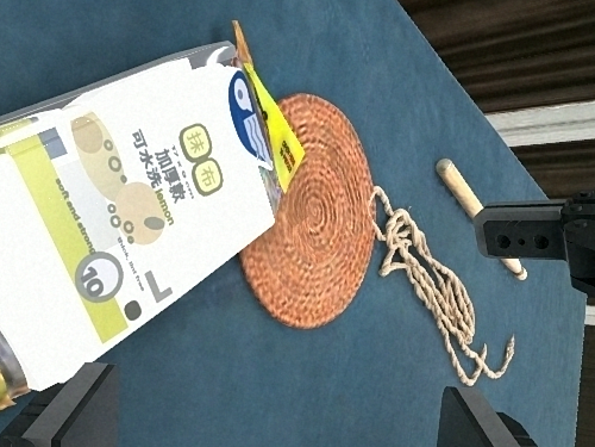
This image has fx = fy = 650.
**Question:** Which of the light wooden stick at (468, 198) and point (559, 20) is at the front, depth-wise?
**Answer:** Pretty sure it's the light wooden stick at (468, 198).

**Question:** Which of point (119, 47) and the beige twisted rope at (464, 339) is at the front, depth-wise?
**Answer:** Pretty sure it's point (119, 47).

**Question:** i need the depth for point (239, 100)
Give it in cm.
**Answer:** Point (239, 100) sits about 35.3 centimetres away.

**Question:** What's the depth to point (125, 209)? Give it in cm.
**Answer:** It's about 29.2 centimetres away.

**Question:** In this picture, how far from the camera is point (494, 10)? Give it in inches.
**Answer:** 44.5 inches from the camera.

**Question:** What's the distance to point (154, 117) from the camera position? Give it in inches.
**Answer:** 12.0 inches.

